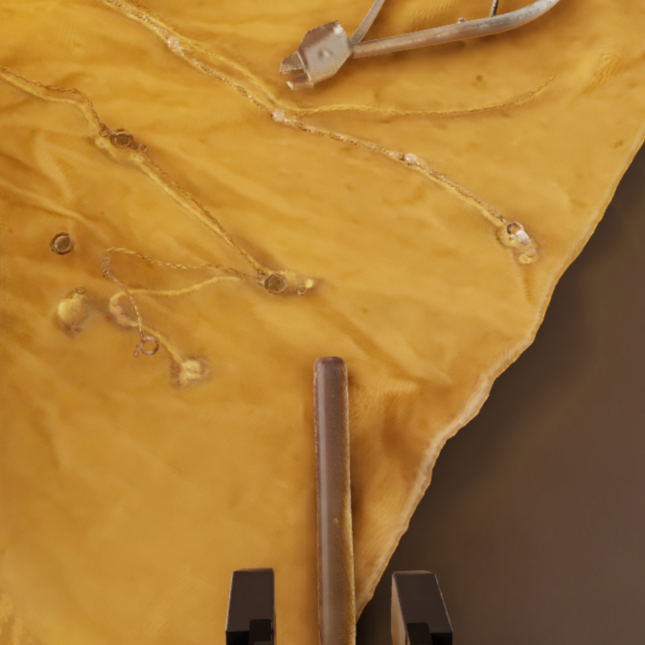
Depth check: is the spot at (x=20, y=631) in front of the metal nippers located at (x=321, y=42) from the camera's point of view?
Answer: yes
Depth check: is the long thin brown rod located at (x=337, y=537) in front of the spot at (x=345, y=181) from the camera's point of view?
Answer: yes
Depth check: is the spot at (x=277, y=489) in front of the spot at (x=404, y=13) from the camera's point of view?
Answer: yes
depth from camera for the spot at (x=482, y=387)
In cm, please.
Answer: 22.6
